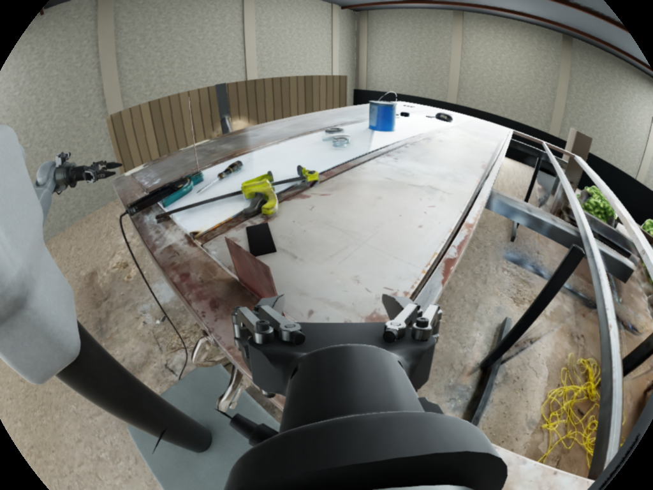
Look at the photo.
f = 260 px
Which would the camera see as farther away: the flat black rectangular slab seen at (263, 239) or the electrode holder seen at (176, 189)?
[A] the electrode holder [B] the flat black rectangular slab
A
Does the yellow green bar clamp seen at (257, 188) lie farther from the camera than the blue paint can seen at (377, 119)?
[A] Yes [B] No
B
Could you figure out which of the spot at (465, 222) and the spot at (256, 320) is farther away?
[A] the spot at (465, 222) [B] the spot at (256, 320)
A
Which is further into the scene, the spot at (290, 228) or the spot at (324, 360)?
[A] the spot at (324, 360) [B] the spot at (290, 228)
B
What's the camera's distance to the spot at (43, 200)?
[A] 411 mm [B] 812 mm
A
The spot at (162, 342) is it farther from camera than the spot at (409, 309)?
[A] No [B] Yes
B
